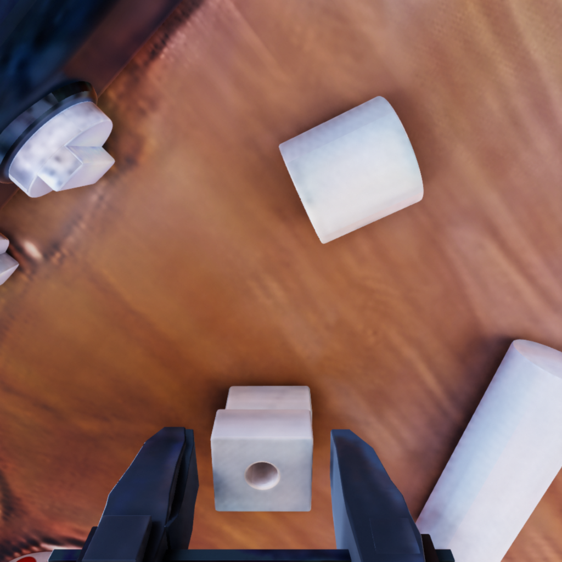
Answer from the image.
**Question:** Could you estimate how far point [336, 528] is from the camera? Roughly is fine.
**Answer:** 0.13 m

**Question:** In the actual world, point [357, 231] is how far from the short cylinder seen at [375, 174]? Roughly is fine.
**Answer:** 0.04 m

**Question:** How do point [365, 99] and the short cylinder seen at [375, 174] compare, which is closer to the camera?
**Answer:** the short cylinder seen at [375, 174]

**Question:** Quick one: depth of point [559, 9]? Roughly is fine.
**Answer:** 0.12 m

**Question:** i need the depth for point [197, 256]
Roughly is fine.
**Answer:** 0.15 m

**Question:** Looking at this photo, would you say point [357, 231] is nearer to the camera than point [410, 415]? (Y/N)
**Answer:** Y

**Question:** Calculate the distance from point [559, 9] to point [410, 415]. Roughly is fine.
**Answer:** 0.14 m

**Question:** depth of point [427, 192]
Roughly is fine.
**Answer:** 0.14 m

